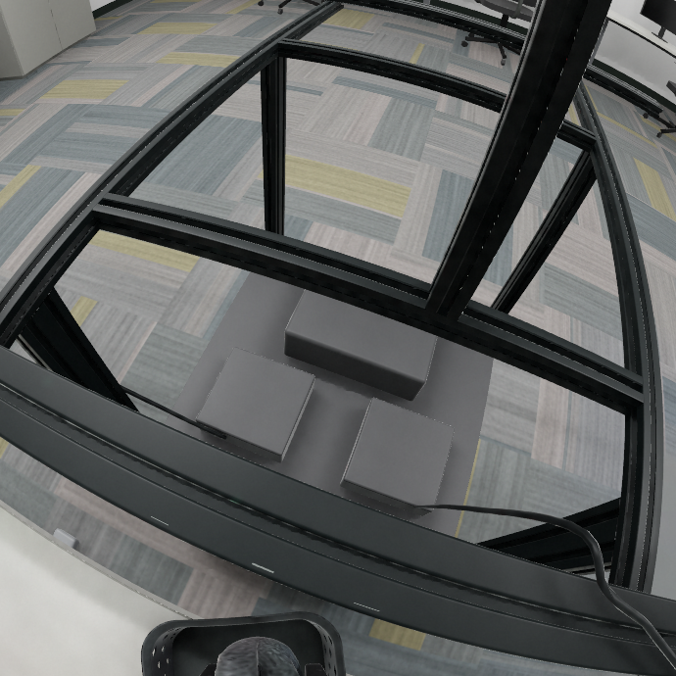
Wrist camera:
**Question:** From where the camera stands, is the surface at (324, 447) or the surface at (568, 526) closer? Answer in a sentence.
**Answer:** The surface at (568, 526) is nearer the lens.

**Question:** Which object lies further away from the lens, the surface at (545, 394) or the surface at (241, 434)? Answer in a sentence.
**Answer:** The surface at (545, 394) is deeper.

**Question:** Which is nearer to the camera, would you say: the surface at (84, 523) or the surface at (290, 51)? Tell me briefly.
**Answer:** the surface at (290, 51)

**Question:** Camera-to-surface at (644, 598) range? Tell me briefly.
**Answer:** 5.7 inches.

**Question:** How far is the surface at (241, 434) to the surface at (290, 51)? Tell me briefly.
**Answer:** Straight line: 18.8 inches.

